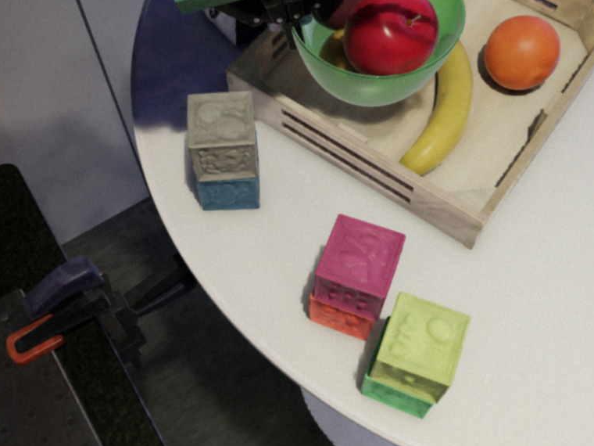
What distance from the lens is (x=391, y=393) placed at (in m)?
0.554

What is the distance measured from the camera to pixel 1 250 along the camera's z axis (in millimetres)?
689

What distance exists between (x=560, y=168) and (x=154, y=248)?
131.0 centimetres

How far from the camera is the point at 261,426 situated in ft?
5.306

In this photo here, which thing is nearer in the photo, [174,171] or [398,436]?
[398,436]

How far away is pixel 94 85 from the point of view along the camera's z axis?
1468mm

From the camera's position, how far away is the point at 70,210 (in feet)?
5.725

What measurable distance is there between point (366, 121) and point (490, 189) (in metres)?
0.153

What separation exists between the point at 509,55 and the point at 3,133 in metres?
1.087

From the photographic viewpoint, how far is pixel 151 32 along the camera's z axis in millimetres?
766

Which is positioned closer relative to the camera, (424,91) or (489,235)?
(489,235)

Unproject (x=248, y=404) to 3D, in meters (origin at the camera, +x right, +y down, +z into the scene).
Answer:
(-0.113, 0.421, 1.641)

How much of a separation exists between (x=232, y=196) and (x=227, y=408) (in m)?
1.096

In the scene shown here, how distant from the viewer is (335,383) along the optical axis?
0.587m

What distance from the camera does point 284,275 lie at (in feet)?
2.076

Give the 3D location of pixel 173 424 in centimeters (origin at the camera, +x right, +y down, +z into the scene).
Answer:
(-28.2, 46.1, 162.1)
